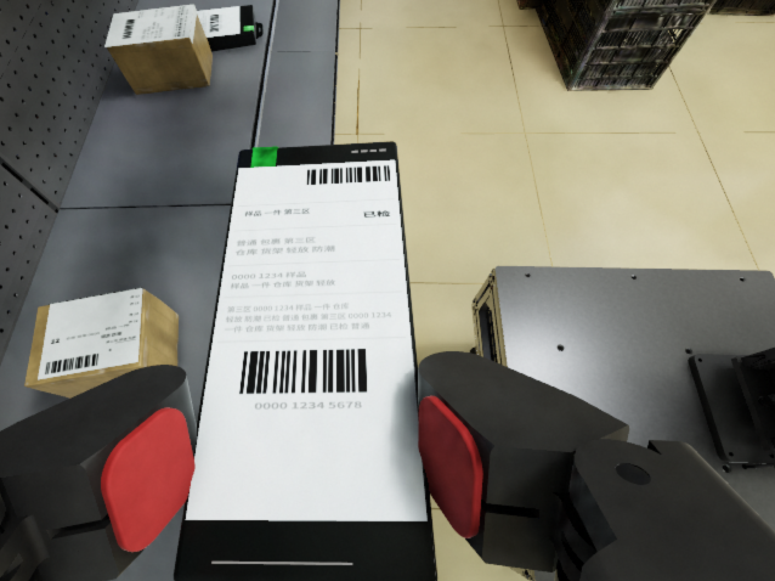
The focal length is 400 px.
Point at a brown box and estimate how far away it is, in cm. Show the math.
Pixel: (154, 35)
Opposite edges: (111, 55), (208, 44)
Apparent size = sqrt((208 - 111)^2 + (55 - 44)^2) = 98 px
Real size: about 15.4 cm
Distance from the camera = focal length * real size / apparent size = 400 * 15.4 / 98 = 62.9 cm
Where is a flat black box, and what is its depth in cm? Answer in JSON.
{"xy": [237, 24], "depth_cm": 72.5}
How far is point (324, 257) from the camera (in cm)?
16.6
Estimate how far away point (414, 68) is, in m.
1.613
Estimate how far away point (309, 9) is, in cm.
153.3
